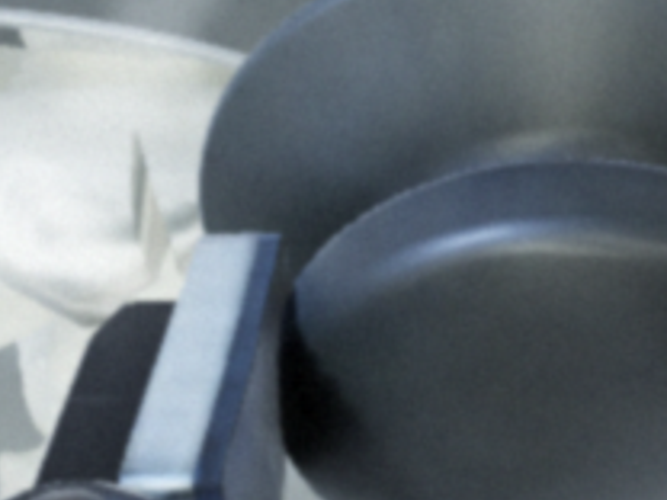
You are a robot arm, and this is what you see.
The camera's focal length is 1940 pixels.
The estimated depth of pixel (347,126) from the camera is 5.8 in.
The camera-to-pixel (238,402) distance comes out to 5.0 in.
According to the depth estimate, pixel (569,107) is 5.6 in from the camera.
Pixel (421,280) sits 5.3 in from the camera.
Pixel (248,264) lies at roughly 5.7 in from the camera.
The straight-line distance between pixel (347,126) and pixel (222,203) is 0.7 in.
